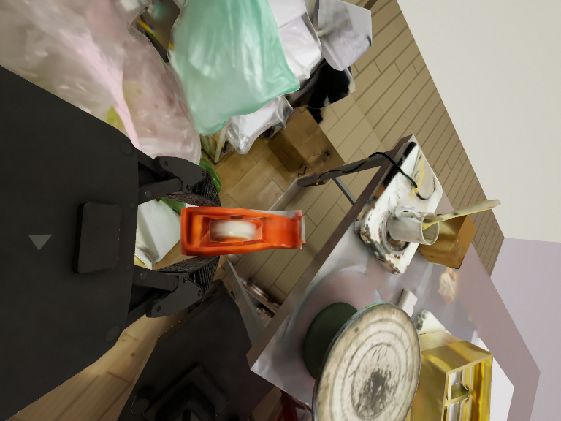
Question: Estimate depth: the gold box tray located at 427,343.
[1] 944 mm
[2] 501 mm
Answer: 2

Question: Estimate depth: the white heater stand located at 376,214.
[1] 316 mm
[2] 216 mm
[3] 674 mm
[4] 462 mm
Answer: 4

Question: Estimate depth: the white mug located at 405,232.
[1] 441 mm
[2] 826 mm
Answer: 1

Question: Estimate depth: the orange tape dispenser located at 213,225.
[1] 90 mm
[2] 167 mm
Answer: 2

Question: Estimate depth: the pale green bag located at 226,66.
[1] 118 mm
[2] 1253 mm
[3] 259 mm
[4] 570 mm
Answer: 3

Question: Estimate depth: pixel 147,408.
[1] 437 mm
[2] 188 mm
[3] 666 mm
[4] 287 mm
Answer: 3

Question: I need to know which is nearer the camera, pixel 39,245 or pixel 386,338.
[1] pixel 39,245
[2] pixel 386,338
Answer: 1

